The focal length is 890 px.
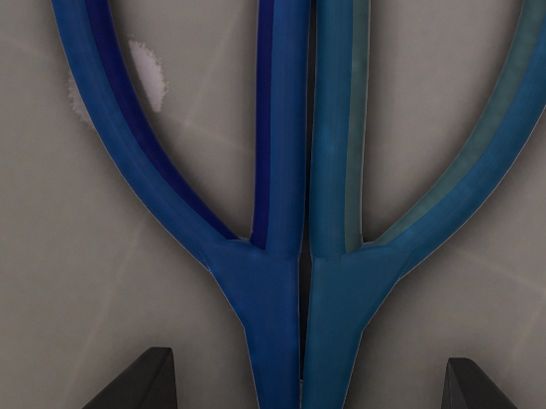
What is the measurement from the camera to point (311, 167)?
0.116 m

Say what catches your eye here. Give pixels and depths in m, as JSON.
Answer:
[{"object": "scissors", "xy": [272, 255], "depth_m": 0.115}]

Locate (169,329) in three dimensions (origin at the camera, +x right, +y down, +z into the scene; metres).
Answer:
(-0.014, 0.017, 0.124)

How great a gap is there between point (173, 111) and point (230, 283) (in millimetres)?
24

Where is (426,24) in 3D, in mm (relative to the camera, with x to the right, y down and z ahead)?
(20, -24, 115)

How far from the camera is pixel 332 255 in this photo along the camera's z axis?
115mm

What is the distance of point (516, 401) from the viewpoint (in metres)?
0.123

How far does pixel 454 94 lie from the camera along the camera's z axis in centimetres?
11.7

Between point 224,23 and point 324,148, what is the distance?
0.85 inches

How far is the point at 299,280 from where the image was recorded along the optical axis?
0.122 metres

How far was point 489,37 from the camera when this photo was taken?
115 millimetres

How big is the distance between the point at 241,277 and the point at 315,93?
0.026 m

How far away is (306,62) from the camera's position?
4.47 inches

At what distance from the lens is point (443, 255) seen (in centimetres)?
12.0
